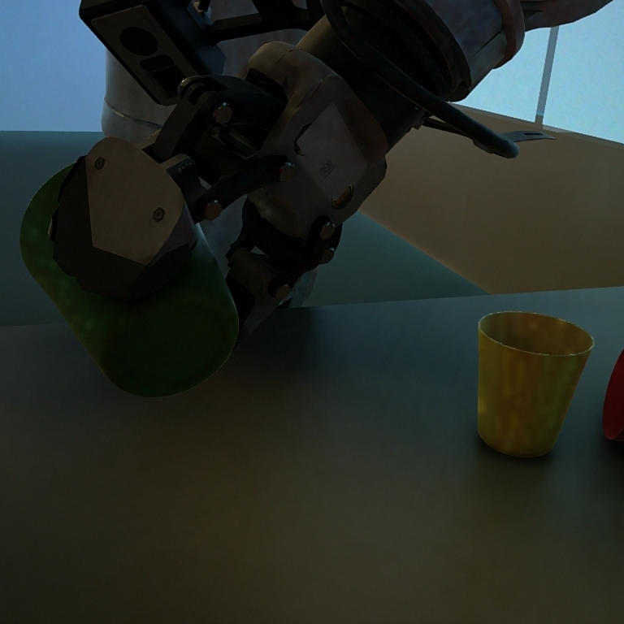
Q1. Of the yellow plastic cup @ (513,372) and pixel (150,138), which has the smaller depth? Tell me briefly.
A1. That would be pixel (150,138).

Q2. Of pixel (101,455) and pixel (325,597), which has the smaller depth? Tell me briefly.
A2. That would be pixel (325,597).

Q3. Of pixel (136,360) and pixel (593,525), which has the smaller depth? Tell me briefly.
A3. That would be pixel (136,360).

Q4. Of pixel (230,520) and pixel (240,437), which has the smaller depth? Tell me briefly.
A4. That would be pixel (230,520).

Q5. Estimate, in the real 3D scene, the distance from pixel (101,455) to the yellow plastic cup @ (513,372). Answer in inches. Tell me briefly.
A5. My estimate is 10.9 in.

